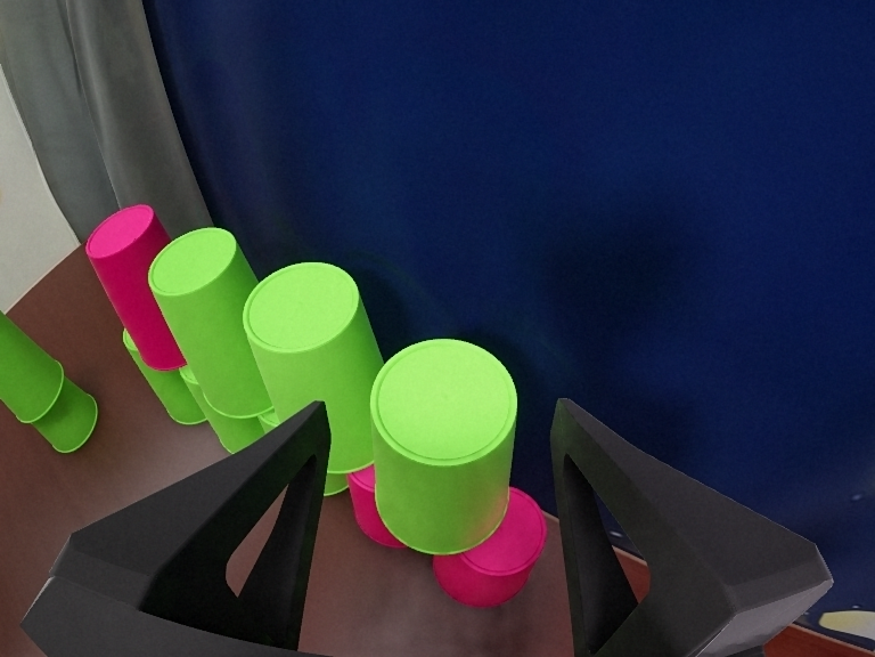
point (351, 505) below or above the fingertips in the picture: below
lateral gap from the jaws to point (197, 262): 10.1 cm left
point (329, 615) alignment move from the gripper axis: 6.4 cm left / 17.7 cm down
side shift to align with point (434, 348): 0.2 cm left
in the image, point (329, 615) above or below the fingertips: below
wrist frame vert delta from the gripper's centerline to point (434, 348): 0.5 cm up
